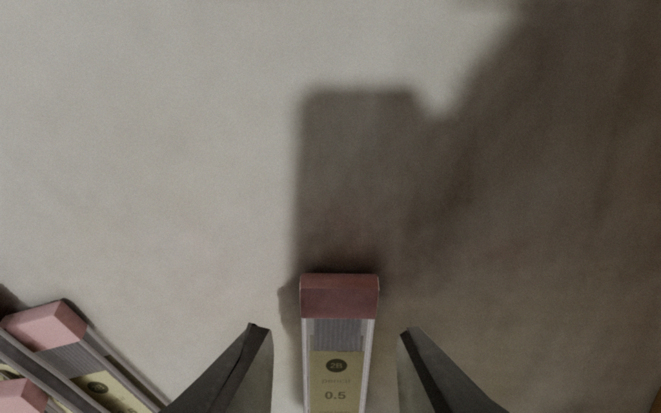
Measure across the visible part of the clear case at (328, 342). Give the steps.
Actual size ≈ 1.8 cm
Edge pixels: (301, 342), (372, 342)
Size in the image = 372 - 301 = 71 px
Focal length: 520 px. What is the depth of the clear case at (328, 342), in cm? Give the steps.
Distance = focal length × actual size / size in the image = 520 × 1.8 / 71 = 13.2 cm
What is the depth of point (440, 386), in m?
0.08
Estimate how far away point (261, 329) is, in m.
0.11
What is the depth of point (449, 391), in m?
0.08
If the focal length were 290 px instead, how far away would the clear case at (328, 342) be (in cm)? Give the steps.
Distance = focal length × actual size / size in the image = 290 × 1.8 / 71 = 7.4 cm
